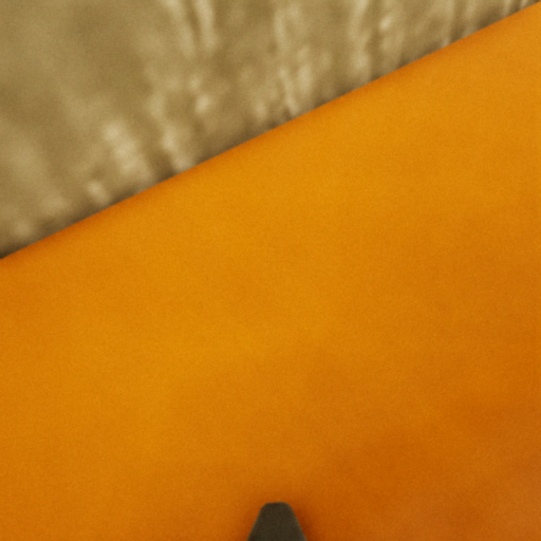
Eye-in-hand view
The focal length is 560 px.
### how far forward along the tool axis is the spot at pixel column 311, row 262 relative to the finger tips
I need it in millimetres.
60 millimetres.

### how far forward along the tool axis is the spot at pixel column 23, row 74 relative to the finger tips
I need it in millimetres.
50 millimetres.

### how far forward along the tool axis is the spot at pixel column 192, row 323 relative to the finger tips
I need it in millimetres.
43 millimetres.

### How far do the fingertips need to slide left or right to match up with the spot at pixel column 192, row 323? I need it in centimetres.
Left: 2.0 centimetres.

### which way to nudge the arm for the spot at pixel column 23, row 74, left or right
Left.

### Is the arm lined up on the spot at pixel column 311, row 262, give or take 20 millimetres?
Nope.

